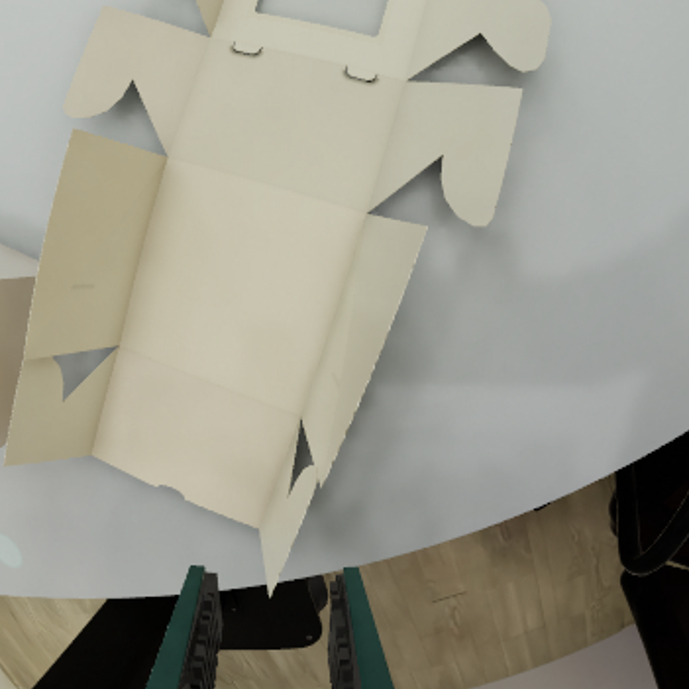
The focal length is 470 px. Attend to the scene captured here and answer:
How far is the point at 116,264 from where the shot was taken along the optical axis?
24.1cm

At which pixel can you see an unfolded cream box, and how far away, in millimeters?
(264, 260), 254 millimeters

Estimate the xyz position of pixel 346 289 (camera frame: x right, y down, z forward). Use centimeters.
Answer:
(0.1, -2.9, 24.8)

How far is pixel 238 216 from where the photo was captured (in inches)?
9.84

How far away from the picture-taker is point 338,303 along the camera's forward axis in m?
0.256

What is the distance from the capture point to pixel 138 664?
503 millimetres

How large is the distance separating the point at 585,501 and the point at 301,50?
1.318 m

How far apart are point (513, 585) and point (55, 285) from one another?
4.675 feet

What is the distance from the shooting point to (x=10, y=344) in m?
0.231

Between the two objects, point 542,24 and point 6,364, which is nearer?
point 542,24

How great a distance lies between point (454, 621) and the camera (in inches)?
49.53

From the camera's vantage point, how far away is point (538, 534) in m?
1.186

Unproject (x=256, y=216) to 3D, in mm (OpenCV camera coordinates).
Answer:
(-48, -70, 249)

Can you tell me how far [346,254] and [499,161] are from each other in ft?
0.312

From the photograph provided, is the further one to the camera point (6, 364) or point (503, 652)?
point (503, 652)

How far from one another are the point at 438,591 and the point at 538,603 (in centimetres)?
33.6

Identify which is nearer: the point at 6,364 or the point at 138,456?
the point at 6,364

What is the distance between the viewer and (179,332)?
0.267 meters
